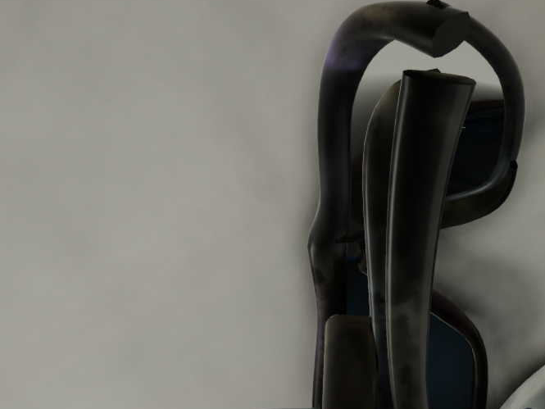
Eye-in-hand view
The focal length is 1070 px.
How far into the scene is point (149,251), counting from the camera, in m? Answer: about 0.239 meters
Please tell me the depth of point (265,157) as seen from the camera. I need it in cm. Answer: about 23.2 centimeters
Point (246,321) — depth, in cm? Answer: about 24.4 centimeters
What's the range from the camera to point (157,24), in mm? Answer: about 224 millimeters
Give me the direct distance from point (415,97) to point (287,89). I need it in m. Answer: about 0.065 meters
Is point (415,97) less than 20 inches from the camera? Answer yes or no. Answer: yes
